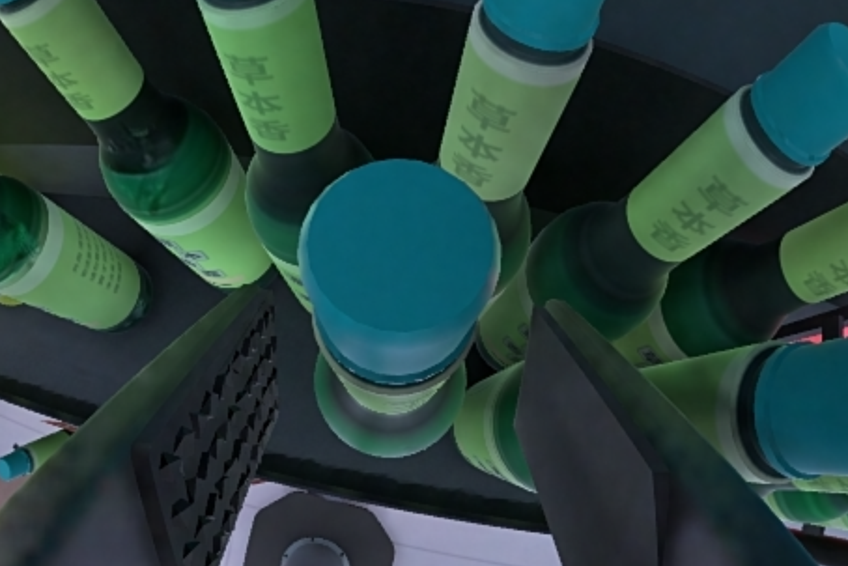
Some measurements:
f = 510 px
To point my fingers straight at the green glass bottle @ (x=163, y=157), up or down in my image?
[A] down
[B] up
Answer: B
Figure out the distance from the fingertips to the point at (x=779, y=264).
[A] 119 mm
[B] 72 mm
[C] 43 mm
Answer: A
Does the green glass bottle @ (x=163, y=157) appear on the right-hand side relative to the gripper?
[A] No
[B] Yes
Answer: A
How far past the fingertips, in the pointing direction, is the green glass bottle @ (x=163, y=157)?
[A] 78 mm
[B] 138 mm
Answer: A
